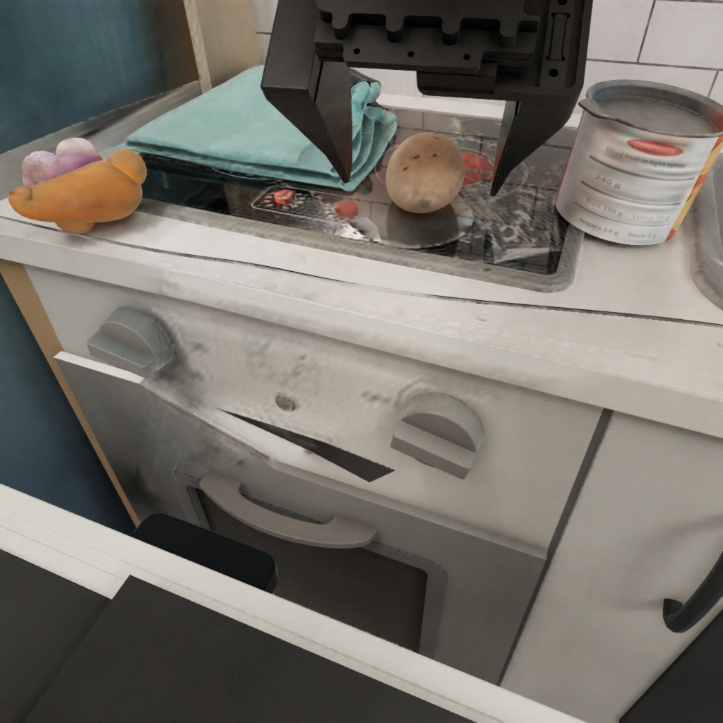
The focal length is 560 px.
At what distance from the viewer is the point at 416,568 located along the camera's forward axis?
38.0 cm

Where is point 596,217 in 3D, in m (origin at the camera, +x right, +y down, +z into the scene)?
(0.114, -0.069, 0.272)

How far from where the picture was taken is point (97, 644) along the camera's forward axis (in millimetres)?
150

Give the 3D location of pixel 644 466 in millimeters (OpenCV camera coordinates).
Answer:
(123, 46, 245)

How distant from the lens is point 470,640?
15.95 inches

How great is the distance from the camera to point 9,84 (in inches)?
14.29

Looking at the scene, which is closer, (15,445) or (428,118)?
(428,118)

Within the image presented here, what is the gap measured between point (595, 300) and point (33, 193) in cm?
26.4

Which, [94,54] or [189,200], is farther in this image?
[94,54]

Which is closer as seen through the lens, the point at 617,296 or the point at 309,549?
the point at 617,296

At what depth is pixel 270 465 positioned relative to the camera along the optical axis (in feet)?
1.16

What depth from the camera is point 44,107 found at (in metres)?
0.39

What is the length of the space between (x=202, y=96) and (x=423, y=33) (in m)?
0.26

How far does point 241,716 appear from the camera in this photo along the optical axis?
0.449 feet

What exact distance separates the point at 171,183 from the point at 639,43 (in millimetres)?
316

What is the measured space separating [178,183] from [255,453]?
16.9 cm

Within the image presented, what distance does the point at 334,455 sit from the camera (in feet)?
1.08

